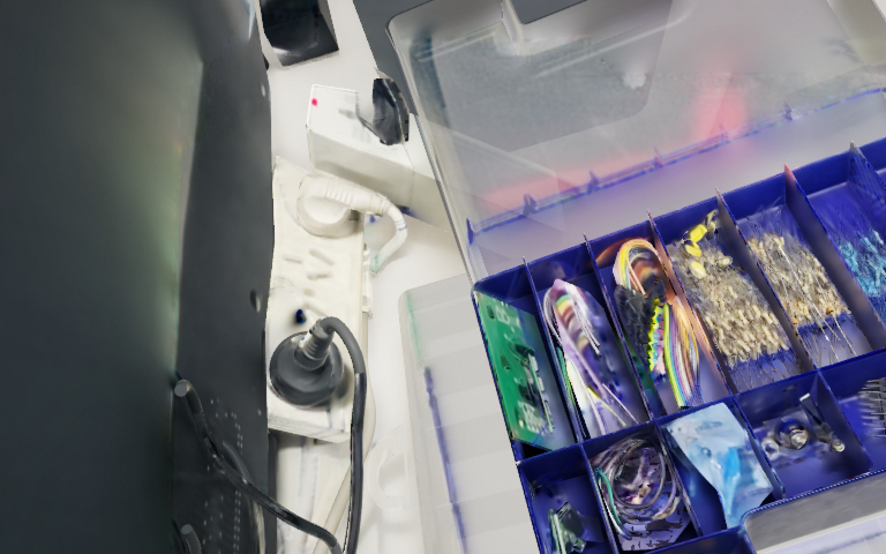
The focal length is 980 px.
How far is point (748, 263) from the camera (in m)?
0.44
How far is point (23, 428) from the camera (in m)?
0.34
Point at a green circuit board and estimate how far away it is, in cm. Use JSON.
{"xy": [540, 392], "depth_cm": 42.3}
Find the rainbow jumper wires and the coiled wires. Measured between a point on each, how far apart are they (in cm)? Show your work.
Rainbow jumper wires: at (674, 379), depth ≈ 40.3 cm
Coiled wires: at (645, 503), depth ≈ 38.0 cm
Offset in the image plane ≈ 4.9 cm
Depth offset = 40.3 - 38.0 = 2.3 cm
Total distance = √(offset in the image plane² + depth offset²) = √(4.9² + 2.3²) = 5.4 cm
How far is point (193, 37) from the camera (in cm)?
57.7
